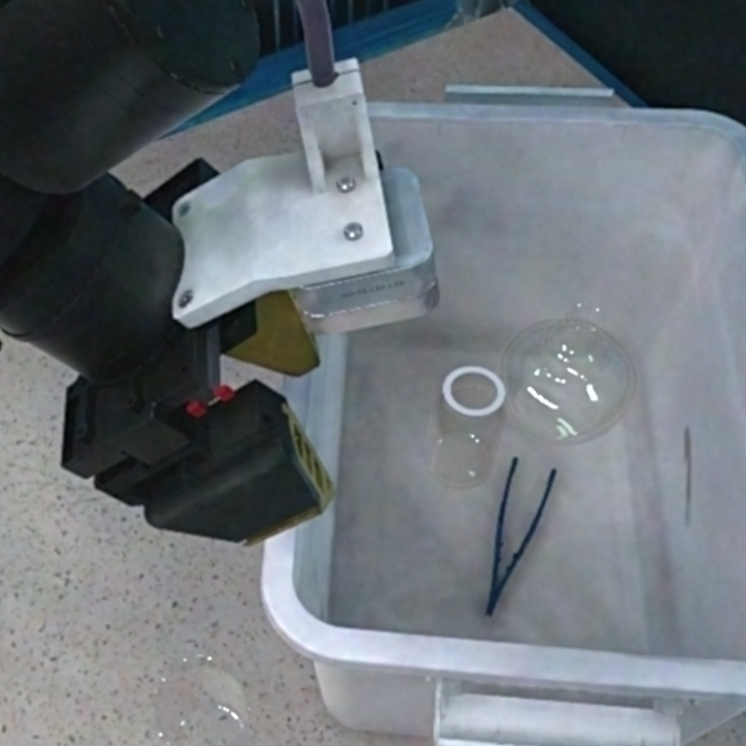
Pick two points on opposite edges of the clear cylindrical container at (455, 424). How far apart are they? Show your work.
Real size ≈ 4.1 cm
Edge pixels: (429, 421), (502, 433)
Size in pixels = √((502 − 429)² + (433 − 421)²) = 74 px
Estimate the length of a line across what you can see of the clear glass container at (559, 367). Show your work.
Real size ≈ 7.9 cm
Edge pixels: (537, 322), (595, 438)
Size in pixels = √((595 − 537)² + (438 − 322)²) = 130 px
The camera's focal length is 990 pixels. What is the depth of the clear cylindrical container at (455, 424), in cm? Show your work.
Depth = focal length × real size / size in pixels = 990 × 4.1 / 74 = 54.9 cm
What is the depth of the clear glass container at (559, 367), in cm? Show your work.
Depth = focal length × real size / size in pixels = 990 × 7.9 / 130 = 60.2 cm
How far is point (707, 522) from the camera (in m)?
0.517
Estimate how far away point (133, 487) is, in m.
0.329
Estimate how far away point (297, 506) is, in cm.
33.1
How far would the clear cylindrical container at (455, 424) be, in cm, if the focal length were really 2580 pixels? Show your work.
Depth = focal length × real size / size in pixels = 2580 × 4.1 / 74 = 142.9 cm
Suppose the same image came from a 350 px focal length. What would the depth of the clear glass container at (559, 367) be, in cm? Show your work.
Depth = focal length × real size / size in pixels = 350 × 7.9 / 130 = 21.3 cm
